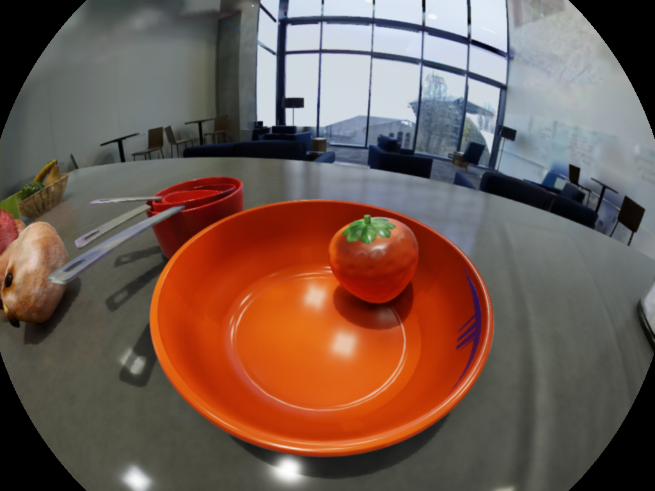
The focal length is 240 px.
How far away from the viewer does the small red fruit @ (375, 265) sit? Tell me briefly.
Approximately 98 millimeters.
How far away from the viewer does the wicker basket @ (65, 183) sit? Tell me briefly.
Approximately 353 millimeters.
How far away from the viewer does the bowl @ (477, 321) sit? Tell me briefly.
Approximately 74 millimeters.
